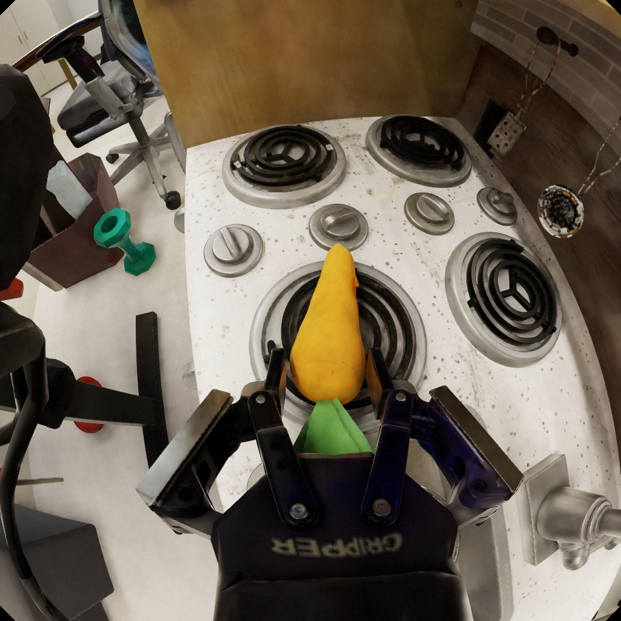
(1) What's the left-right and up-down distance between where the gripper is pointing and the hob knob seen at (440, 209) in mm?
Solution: right 111mm and up 72mm
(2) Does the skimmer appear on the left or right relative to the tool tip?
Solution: right
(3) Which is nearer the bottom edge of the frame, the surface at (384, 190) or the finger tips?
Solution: the finger tips
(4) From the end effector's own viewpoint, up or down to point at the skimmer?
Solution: up
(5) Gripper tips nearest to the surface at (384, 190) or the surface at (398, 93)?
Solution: the surface at (384, 190)
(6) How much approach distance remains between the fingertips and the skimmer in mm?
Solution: 71mm
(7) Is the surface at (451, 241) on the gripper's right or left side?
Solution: right
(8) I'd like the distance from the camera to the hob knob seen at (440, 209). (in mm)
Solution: 244mm
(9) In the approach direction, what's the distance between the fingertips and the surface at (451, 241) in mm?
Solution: 115mm
